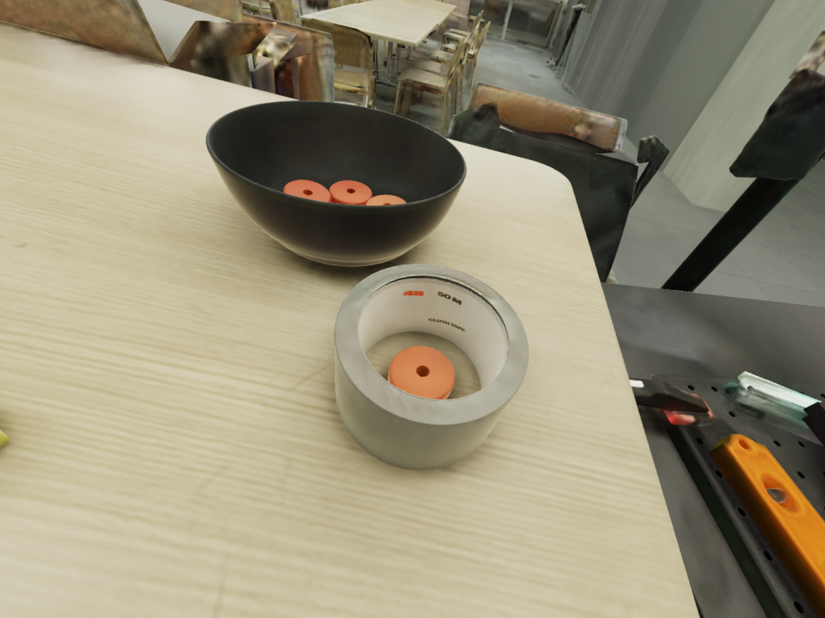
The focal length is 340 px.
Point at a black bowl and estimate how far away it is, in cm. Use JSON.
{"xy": [295, 137], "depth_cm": 29.1}
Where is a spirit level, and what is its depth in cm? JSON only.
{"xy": [749, 459], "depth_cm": 25.2}
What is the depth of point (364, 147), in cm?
31.7
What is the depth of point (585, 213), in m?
0.678
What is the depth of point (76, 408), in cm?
15.3
